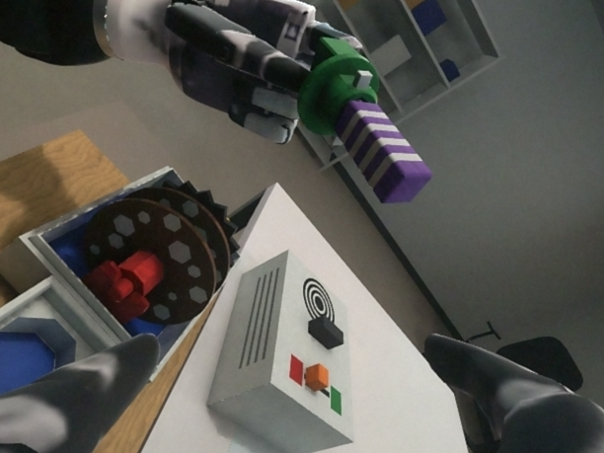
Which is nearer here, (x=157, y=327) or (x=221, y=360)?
(x=157, y=327)

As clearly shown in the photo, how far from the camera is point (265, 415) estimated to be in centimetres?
35.2

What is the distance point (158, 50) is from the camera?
0.230m

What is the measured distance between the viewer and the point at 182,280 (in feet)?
0.916

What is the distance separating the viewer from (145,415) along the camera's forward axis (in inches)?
11.72

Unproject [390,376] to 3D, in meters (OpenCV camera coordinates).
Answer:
(0.178, 0.300, 0.727)

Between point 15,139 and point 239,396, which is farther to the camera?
point 15,139

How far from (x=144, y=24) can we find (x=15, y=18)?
0.079 metres

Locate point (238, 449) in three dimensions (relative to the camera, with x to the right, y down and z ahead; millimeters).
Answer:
(-62, 216, 357)

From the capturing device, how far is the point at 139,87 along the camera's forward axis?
5.649 feet

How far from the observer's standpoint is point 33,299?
23.5 centimetres

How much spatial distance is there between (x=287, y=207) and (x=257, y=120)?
1.519 feet

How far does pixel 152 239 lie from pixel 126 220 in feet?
0.077

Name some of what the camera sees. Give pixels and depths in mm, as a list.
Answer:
- white box (269, 325): 368 mm
- green knob (347, 83): 153 mm
- purple striped block (381, 139): 138 mm

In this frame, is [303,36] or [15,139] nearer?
[303,36]

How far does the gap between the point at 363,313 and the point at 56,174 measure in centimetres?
61.2

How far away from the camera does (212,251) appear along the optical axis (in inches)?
11.63

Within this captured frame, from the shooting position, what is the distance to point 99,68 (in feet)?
5.068
